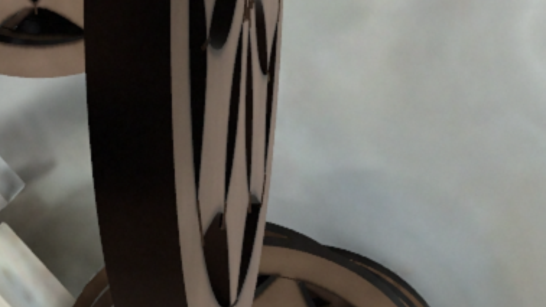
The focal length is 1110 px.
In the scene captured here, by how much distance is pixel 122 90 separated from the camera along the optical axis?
120 millimetres

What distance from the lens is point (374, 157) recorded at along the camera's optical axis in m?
0.460

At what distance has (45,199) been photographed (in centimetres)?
48.0

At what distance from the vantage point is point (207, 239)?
172 millimetres

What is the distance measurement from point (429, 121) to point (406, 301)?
7.5cm

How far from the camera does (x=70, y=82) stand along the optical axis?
0.463 meters

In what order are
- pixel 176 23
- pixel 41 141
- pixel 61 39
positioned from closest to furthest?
pixel 176 23 → pixel 61 39 → pixel 41 141

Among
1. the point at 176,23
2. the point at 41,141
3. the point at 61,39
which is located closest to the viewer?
the point at 176,23

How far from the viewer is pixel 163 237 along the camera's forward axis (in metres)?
0.129

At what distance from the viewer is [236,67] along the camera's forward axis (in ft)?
0.586

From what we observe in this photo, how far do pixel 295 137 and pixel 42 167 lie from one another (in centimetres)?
10.9

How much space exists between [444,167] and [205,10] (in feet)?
1.082

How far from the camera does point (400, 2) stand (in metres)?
0.441

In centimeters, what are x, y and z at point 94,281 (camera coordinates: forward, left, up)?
(42.8, 6.8, -4.9)

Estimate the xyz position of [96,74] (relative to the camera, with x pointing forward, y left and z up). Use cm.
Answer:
(11.9, 1.9, 0.9)

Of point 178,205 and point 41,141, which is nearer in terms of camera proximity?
point 178,205

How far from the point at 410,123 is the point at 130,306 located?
327mm

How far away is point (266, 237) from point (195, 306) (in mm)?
261

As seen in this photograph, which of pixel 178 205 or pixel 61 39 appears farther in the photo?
pixel 61 39

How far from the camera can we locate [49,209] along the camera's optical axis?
481mm

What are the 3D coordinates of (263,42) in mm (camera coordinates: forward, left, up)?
(217, 2, 22)

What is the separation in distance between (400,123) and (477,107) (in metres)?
0.032
